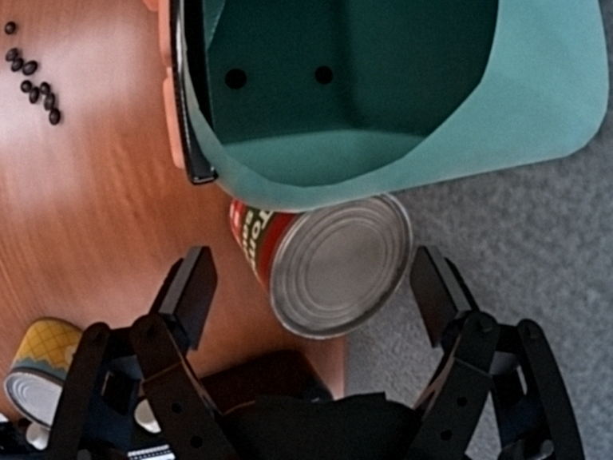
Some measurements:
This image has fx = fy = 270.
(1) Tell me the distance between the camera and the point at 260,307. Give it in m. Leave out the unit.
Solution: 0.193
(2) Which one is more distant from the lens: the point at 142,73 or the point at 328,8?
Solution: point at 328,8
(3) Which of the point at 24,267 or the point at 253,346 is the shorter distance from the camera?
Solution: point at 24,267
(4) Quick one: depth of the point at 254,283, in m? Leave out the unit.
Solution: 0.184
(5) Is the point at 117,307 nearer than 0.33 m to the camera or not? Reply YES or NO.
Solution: YES
